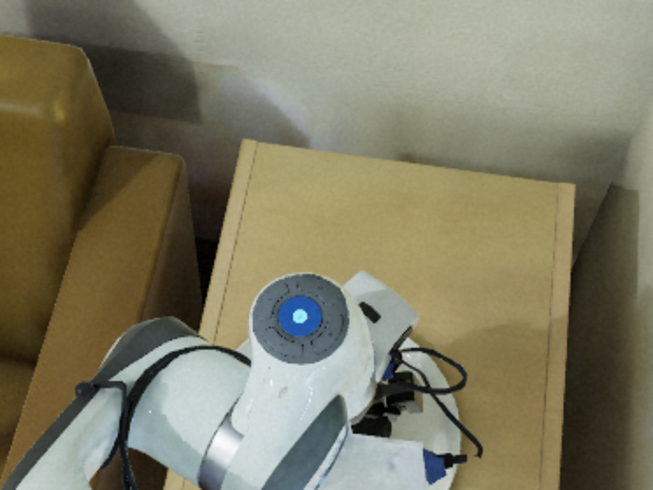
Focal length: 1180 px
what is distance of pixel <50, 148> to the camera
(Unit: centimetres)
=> ~131 cm
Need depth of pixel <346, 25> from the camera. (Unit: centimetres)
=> ~151 cm
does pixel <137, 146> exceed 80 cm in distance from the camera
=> yep
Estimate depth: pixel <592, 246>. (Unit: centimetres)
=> ~180 cm
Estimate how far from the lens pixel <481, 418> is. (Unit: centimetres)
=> ~126 cm
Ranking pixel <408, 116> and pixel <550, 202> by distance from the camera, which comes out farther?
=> pixel <408, 116>
